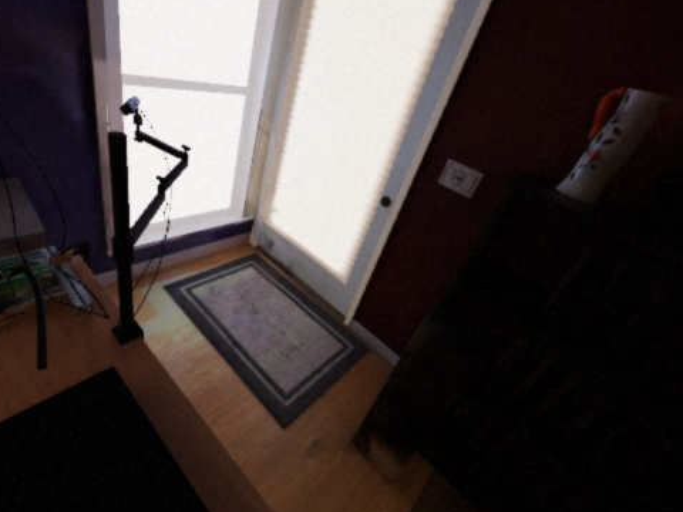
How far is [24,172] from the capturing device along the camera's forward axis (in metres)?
1.243

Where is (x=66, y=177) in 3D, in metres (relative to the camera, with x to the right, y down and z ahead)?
(-1.303, -0.379, 1.373)

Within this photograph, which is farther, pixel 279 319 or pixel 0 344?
pixel 279 319

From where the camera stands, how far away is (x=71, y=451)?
527 millimetres

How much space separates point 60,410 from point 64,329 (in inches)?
11.74

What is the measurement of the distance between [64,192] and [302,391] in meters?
1.527

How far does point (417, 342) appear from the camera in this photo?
48.72 inches

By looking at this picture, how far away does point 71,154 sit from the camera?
4.394 feet

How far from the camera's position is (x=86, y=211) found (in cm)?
152.8

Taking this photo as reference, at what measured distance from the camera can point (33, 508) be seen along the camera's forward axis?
1.516ft

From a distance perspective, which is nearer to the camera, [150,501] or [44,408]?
[150,501]

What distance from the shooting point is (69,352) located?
0.733 meters

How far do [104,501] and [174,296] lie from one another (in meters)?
1.606

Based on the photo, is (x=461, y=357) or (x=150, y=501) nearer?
(x=150, y=501)

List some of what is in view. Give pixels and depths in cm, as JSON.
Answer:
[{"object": "door mat", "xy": [286, 361], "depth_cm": 185.2}]

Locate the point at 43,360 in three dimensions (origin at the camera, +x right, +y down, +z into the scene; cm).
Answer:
(-60.4, 20.5, 60.9)

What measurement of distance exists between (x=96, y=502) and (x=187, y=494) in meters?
0.133

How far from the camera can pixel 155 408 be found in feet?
2.325
